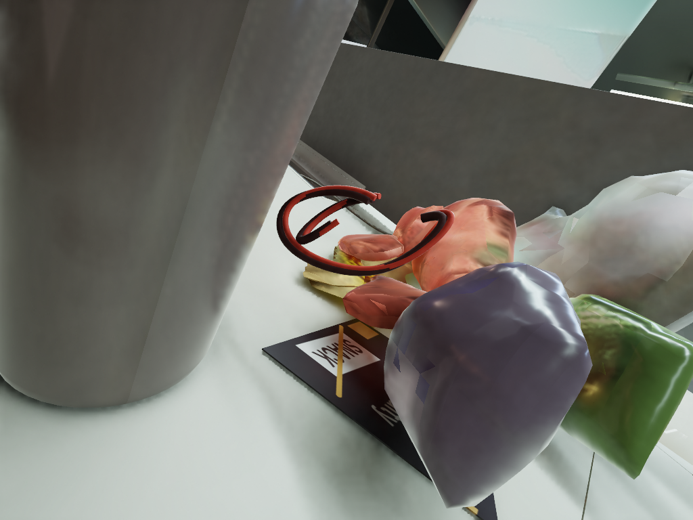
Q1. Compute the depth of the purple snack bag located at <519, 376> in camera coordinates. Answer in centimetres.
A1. About 9.7 centimeters.

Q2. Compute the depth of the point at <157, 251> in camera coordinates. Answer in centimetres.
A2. About 7.3 centimeters.

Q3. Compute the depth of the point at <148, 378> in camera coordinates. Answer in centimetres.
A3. About 9.7 centimeters.

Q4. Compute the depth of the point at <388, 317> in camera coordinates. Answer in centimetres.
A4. About 17.3 centimeters.

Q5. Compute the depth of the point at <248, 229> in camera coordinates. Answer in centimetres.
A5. About 9.1 centimeters.

